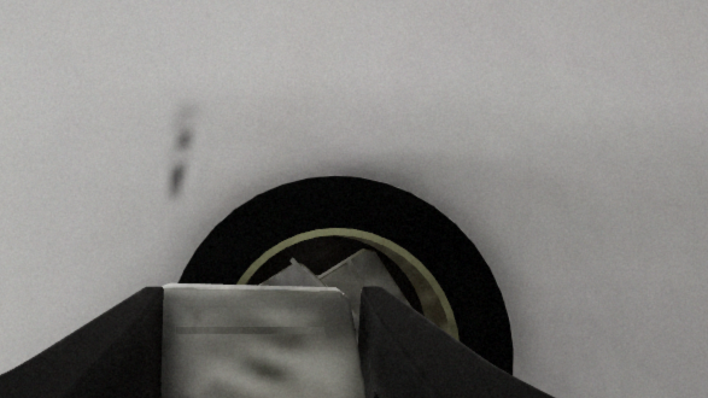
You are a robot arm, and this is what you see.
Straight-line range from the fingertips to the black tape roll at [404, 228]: 1.2 inches.
